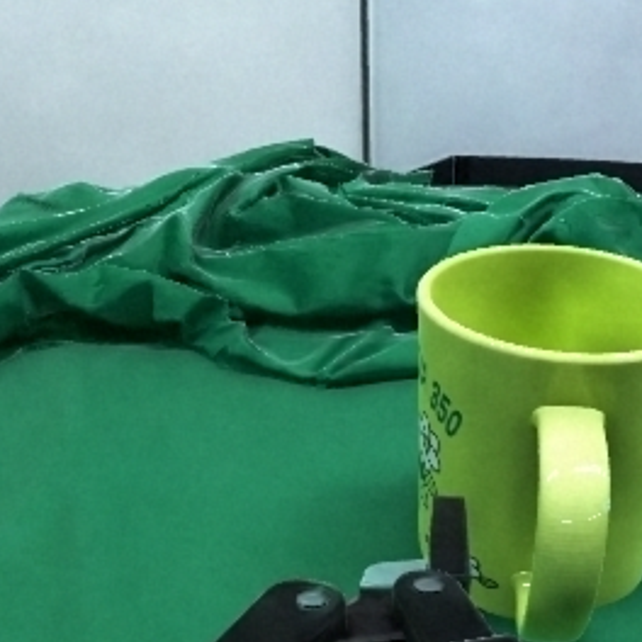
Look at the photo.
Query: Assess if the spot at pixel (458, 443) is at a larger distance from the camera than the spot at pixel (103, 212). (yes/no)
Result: No
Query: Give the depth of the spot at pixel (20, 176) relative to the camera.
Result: 1466 mm
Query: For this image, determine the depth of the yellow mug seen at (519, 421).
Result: 185 mm
